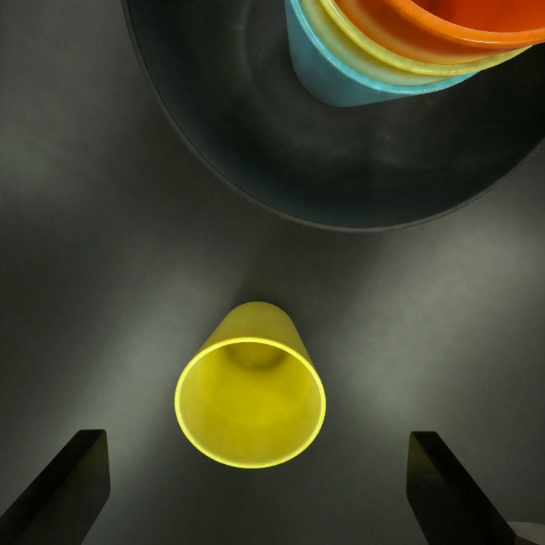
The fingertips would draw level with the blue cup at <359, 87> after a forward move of 1.5 centimetres.
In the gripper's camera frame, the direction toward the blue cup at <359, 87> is up.
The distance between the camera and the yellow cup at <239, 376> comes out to 24.5 centimetres.
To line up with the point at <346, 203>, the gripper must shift right.
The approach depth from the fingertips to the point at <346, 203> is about 6.4 centimetres.
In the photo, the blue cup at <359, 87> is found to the right of the gripper.
